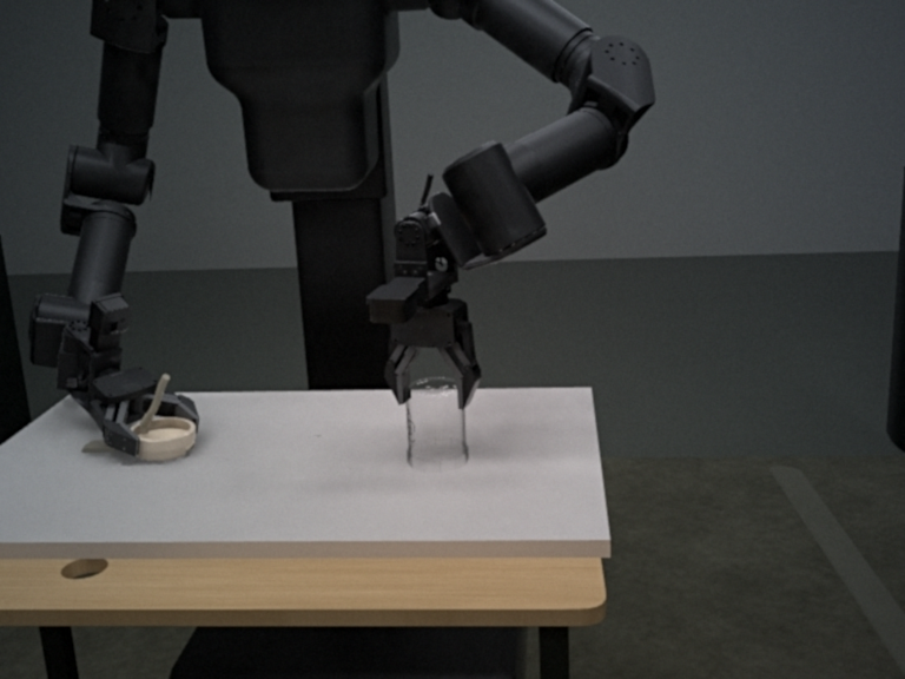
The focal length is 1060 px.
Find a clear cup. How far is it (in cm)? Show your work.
Pixel: (440, 414)
Edges: (436, 377), (438, 472)
Size in pixels = √((438 - 436)² + (472 - 377)²) = 95 px
Real size ≈ 11.7 cm
Depth = focal length × real size / size in pixels = 1060 × 11.7 / 95 = 130.5 cm
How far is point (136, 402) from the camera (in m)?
1.408
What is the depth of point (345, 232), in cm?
173.3
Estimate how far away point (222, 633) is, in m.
1.797
